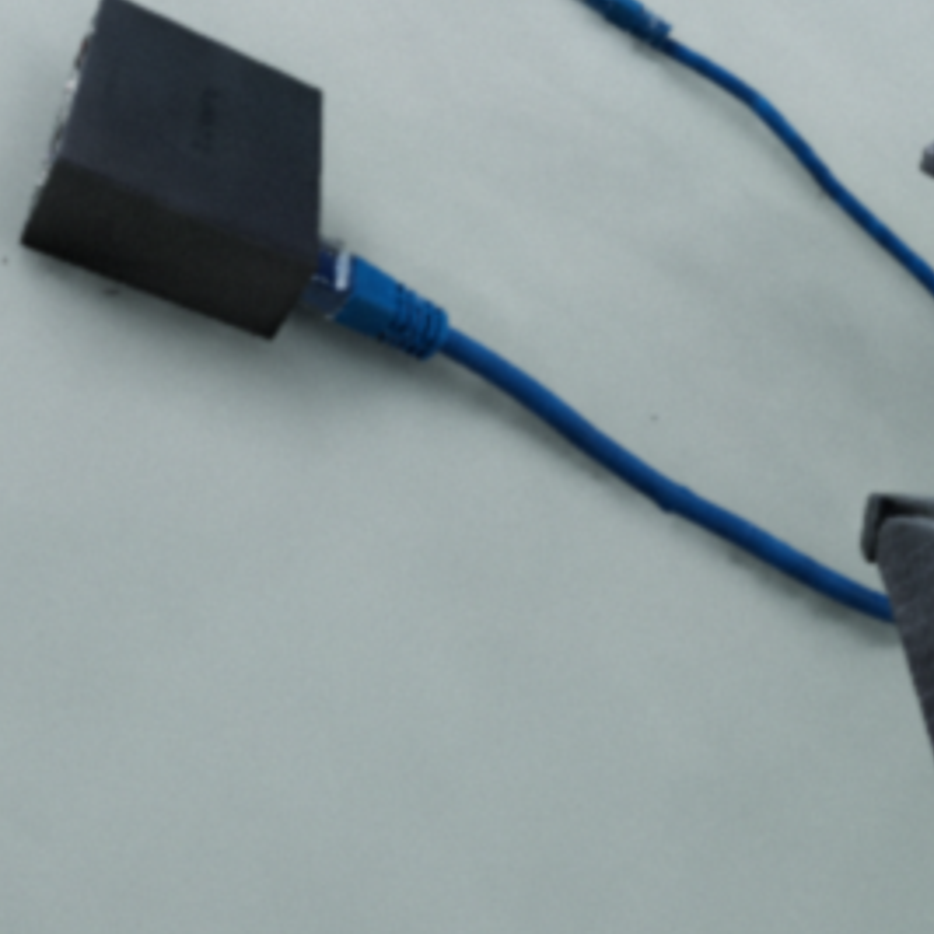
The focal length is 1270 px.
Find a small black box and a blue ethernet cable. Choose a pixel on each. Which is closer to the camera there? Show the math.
Small black box: pixel (201, 155), depth ≈ 21.1 cm
Blue ethernet cable: pixel (813, 578), depth ≈ 24.7 cm
Comparison: 21.1 < 24.7
Closer: small black box
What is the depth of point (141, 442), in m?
0.19
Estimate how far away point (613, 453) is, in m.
0.24
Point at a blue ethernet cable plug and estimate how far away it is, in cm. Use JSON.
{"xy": [355, 299], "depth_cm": 22.2}
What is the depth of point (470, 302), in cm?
25.9
